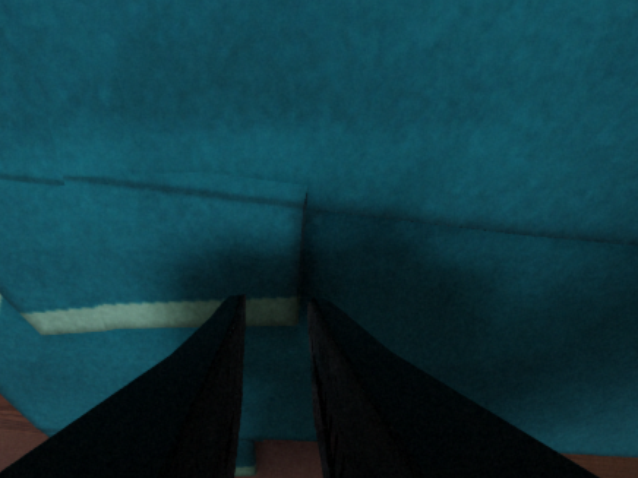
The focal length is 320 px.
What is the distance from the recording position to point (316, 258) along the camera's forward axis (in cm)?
11.2

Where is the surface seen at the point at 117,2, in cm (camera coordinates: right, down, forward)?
(-4.2, -4.9, 5.9)

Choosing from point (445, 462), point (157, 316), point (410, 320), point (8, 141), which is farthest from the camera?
point (410, 320)

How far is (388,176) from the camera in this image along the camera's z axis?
92mm

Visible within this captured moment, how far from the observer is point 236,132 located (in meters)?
0.078

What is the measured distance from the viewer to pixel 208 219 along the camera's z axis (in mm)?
89

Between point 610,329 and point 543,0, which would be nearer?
point 543,0

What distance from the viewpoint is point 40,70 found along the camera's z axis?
0.205 feet

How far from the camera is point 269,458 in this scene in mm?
214

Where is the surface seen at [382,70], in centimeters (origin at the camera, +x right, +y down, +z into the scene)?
(1.4, -3.9, 7.6)

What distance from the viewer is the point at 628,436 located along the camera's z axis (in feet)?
0.722

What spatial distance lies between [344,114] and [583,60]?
54 mm

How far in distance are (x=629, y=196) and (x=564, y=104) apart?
0.041 m

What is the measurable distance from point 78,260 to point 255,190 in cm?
6.5

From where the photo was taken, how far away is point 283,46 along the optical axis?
0.227 ft

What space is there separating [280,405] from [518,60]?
0.167m

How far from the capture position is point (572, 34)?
0.078 metres

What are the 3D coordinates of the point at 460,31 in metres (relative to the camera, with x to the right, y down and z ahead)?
(0.030, -0.046, 0.074)

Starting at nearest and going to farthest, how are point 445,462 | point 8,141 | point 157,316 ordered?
point 445,462 → point 8,141 → point 157,316

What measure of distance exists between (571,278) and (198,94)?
0.142 m

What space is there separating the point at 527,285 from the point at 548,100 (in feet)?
0.235

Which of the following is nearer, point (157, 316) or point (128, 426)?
point (128, 426)

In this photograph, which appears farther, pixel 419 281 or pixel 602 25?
pixel 419 281
